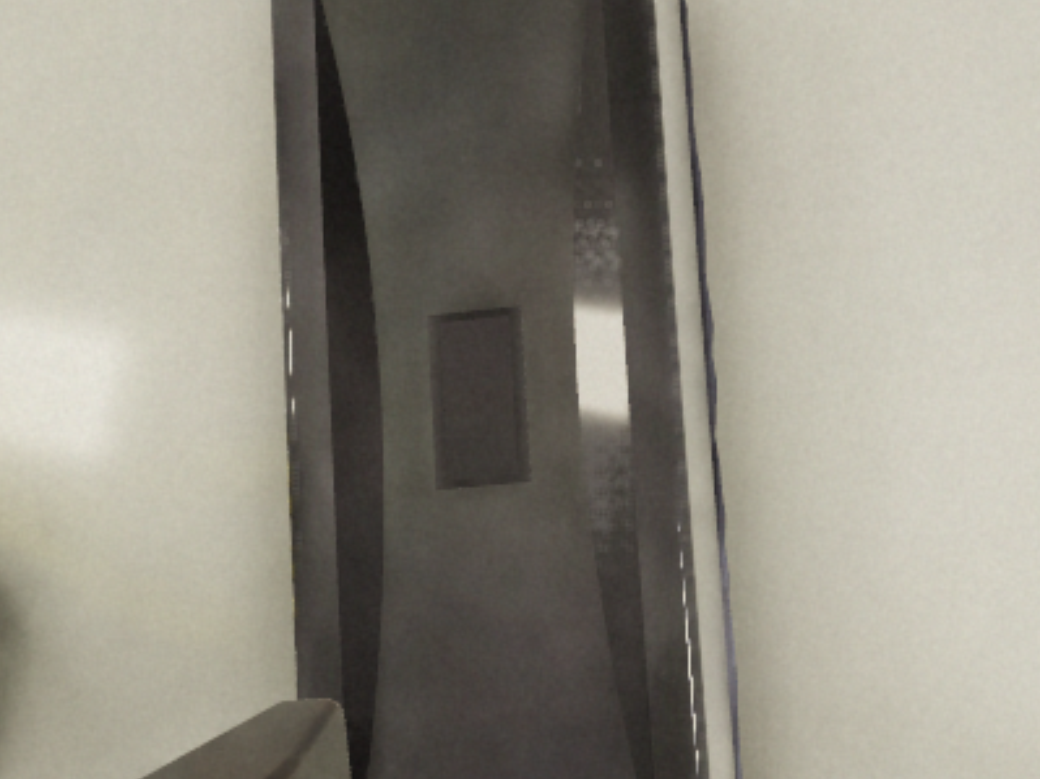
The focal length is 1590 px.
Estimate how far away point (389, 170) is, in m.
0.192
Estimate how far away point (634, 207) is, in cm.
18.5
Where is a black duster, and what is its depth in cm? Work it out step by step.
Position in the image: (462, 186)
Endpoints: (287, 427), (716, 398)
Size in pixels = √((716 - 287)² + (427 - 398)²) = 430 px
True size ≈ 5.4 cm
Depth = focal length × true size / size in pixels = 1590 × 5.4 / 430 = 20.0 cm
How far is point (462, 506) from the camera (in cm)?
18.6
